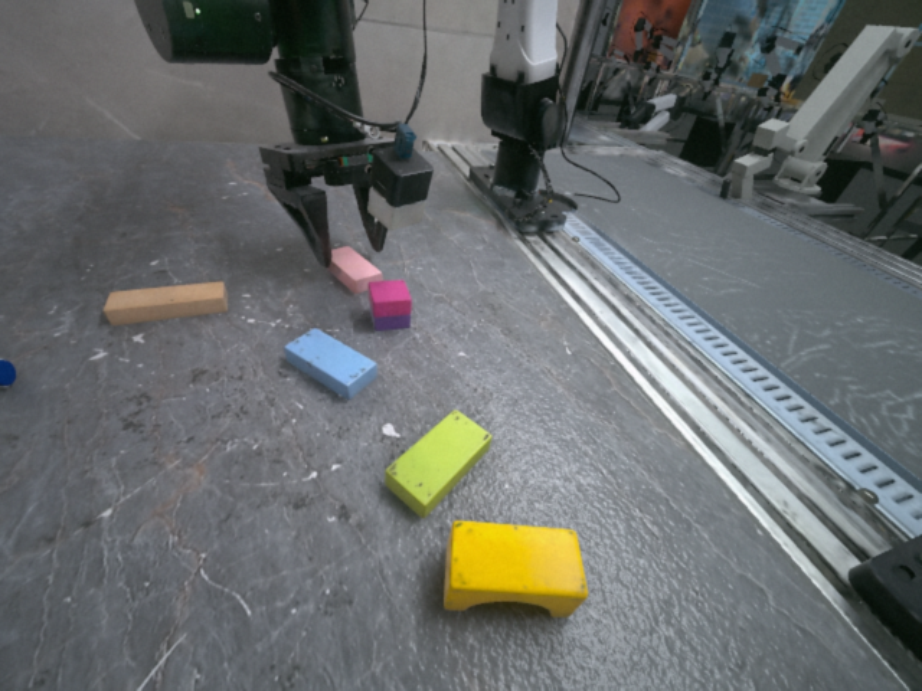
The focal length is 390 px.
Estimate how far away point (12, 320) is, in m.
0.281
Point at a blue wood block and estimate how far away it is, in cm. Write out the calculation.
Position in the image: (323, 364)
Edge pixels: (296, 339), (367, 384)
Span in pixels = √((367 - 296)² + (384 - 339)²) = 84 px
Actual span ≈ 6.1 cm
Distance = focal length · actual span / span in pixels = 390 · 6.1 / 84 = 28.3 cm
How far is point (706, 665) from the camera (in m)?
0.173
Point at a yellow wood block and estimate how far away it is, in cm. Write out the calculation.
Position in the image: (476, 577)
Edge pixels: (445, 564), (584, 574)
Span in pixels = √((584 - 445)² + (574 - 564)²) = 139 px
Actual span ≈ 6.0 cm
Distance = focal length · actual span / span in pixels = 390 · 6.0 / 139 = 16.8 cm
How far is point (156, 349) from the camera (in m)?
0.276
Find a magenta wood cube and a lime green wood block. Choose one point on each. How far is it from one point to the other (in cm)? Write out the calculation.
Magenta wood cube: pixel (394, 297), depth ≈ 30.6 cm
Lime green wood block: pixel (435, 471), depth ≈ 21.2 cm
Gap in the image plane ≈ 11.3 cm
Depth gap = 30.6 - 21.2 = 9.4 cm
Total distance = √(gap in the image plane² + depth gap²) = √(11.3² + 9.4²) = 14.7 cm
